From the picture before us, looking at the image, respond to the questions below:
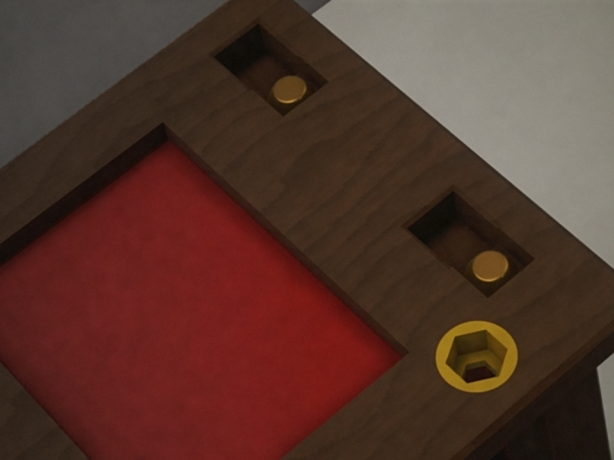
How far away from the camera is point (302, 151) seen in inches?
14.55

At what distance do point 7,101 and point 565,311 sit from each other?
30.5cm

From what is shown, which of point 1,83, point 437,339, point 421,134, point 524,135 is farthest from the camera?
point 524,135

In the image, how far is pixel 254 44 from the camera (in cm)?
39.2

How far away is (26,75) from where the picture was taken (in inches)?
24.00

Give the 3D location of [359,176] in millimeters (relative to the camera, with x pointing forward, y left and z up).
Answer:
(365, -10, 10)

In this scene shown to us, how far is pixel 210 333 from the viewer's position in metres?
0.358

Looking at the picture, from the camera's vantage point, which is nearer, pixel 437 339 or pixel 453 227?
pixel 437 339

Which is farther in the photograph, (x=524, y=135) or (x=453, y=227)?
(x=524, y=135)

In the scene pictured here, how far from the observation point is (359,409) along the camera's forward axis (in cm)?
33.9

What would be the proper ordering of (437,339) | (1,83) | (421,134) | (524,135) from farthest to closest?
(524,135), (1,83), (421,134), (437,339)

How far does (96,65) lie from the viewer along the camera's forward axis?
0.629 metres

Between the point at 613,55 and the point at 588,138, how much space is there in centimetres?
3.5

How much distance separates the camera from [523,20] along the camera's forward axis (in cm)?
67.5

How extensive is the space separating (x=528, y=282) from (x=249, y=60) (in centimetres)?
8.0

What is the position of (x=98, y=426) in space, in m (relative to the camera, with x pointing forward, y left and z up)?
(0.350, 0.036, -0.034)

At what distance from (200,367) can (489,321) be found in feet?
0.171

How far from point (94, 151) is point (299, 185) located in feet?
0.133

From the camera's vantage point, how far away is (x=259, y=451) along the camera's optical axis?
0.344m

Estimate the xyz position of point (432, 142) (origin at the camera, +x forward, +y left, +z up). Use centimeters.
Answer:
(36.7, -2.3, 1.6)

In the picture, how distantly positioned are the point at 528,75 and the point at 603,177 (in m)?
0.048

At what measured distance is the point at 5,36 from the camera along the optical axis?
592 mm
